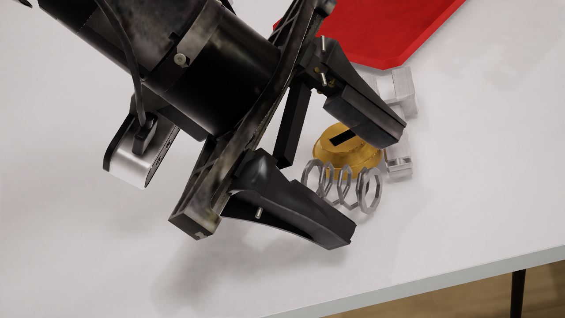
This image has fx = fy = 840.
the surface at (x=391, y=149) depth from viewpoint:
19.8 in
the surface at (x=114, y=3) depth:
15.5 in
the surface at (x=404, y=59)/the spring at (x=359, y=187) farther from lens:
the surface at (x=404, y=59)
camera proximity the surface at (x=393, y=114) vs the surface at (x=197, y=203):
the surface at (x=197, y=203)
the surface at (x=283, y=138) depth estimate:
17.6 in
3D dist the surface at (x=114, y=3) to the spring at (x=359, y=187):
6.5 in
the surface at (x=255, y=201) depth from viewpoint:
17.3 in
